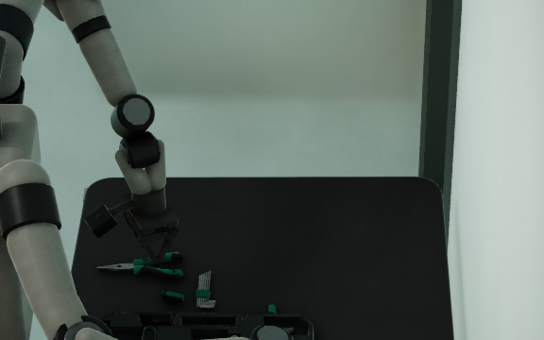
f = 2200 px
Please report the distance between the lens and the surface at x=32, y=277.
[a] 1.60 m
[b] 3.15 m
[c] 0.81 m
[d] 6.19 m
[b]
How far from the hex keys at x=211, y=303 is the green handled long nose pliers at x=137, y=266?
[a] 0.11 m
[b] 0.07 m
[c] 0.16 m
[c]
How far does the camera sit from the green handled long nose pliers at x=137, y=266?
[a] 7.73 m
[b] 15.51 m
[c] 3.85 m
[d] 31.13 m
[c]
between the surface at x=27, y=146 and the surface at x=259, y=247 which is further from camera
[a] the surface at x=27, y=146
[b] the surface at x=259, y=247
[b]
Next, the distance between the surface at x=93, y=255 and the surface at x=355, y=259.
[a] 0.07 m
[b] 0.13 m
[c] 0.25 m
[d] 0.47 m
[d]
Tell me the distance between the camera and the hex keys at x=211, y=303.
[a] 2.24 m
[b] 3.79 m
[b]
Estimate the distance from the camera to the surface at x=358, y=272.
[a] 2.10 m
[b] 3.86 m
[b]
